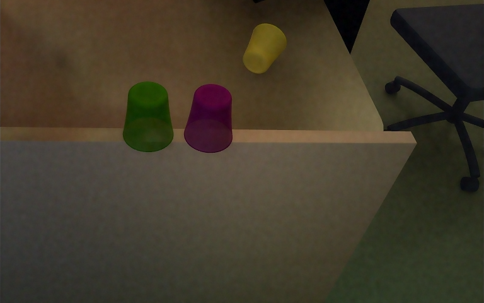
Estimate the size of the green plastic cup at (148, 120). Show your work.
True size ≈ 10.3 cm
Edges: (148, 81), (148, 152)
Size in pixels = 152 - 81 = 71 px
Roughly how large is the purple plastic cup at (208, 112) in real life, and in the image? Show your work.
True size ≈ 10.3 cm
Edges: (208, 84), (208, 152)
Size in pixels = 152 - 84 = 68 px
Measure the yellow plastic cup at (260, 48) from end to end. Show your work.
True size ≈ 10.3 cm
Edges: (245, 66), (278, 28)
Size in pixels = sqrt((278 - 245)^2 + (66 - 28)^2) = 50 px
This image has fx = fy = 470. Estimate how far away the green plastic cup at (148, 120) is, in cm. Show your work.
Distance from the camera = focal length * true size / size in pixels = 470 * 10.3 / 71 = 68.2 cm
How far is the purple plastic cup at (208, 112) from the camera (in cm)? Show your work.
Distance from the camera = focal length * true size / size in pixels = 470 * 10.3 / 68 = 71.2 cm
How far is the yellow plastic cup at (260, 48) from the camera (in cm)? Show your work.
Distance from the camera = focal length * true size / size in pixels = 470 * 10.3 / 50 = 96.8 cm
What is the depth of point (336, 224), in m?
0.95
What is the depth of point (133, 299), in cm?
108.5
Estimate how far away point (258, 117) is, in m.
0.87
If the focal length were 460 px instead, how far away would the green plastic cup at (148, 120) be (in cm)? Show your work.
Distance from the camera = focal length * true size / size in pixels = 460 * 10.3 / 71 = 66.7 cm
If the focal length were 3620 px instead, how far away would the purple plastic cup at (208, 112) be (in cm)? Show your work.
Distance from the camera = focal length * true size / size in pixels = 3620 * 10.3 / 68 = 548.3 cm
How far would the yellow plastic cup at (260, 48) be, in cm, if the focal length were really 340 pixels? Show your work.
Distance from the camera = focal length * true size / size in pixels = 340 * 10.3 / 50 = 70.0 cm
